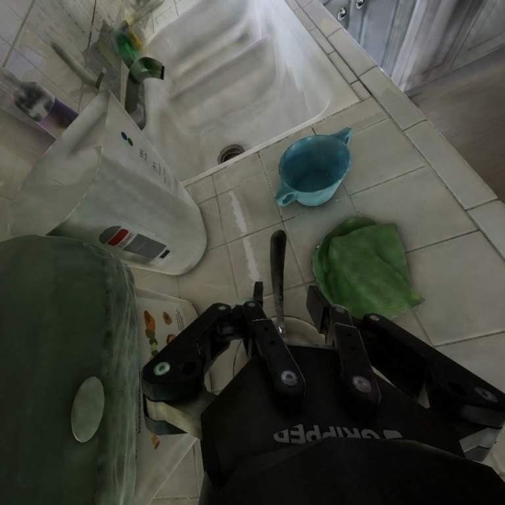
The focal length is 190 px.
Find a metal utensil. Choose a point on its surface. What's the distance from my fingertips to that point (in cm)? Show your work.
Where the fingertips would meet: pixel (285, 293), depth ~ 16.8 cm
Metal utensil: pixel (277, 259), depth ~ 21.6 cm
Ahead = object depth - fingertip depth = 21.6 - 16.8 = 4.8 cm
Right of the fingertips ~ 0.0 cm
Down from the fingertips ~ -2.8 cm
Distance = sqrt(ahead**2 + right**2 + down**2) = sqrt(4.8**2 + 0.0**2 + (-2.8)**2) = 5.6 cm
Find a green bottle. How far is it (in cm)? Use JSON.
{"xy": [126, 55], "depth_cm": 64.6}
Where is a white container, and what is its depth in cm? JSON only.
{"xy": [77, 178], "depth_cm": 25.6}
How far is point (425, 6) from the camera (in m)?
0.866
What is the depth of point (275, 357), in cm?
7.5
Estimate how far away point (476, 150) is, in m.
1.080
